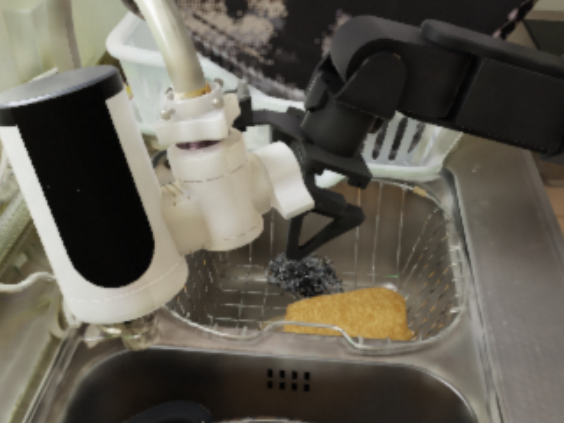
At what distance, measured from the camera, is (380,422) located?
1.962 feet

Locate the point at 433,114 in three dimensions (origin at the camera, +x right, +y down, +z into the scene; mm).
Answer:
(131, -83, 560)

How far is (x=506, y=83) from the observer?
1.781ft

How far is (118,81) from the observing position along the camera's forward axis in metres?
0.315

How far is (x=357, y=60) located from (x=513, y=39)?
75.6 centimetres

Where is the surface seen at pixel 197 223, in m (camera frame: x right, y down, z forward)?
(-0.044, 0.007, 0.345)

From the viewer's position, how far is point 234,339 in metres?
0.578

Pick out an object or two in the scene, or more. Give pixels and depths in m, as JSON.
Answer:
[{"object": "tap", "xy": [67, 190], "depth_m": 0.302}]

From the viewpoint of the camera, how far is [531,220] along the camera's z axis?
722mm

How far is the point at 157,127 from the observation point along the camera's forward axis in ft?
1.068

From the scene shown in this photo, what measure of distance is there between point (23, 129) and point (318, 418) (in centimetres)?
41.5

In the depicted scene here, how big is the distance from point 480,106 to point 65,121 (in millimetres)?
376

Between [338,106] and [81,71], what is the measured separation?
0.259 meters

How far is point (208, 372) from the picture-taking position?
0.581 meters

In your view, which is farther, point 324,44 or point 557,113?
point 324,44

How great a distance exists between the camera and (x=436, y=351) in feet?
1.863
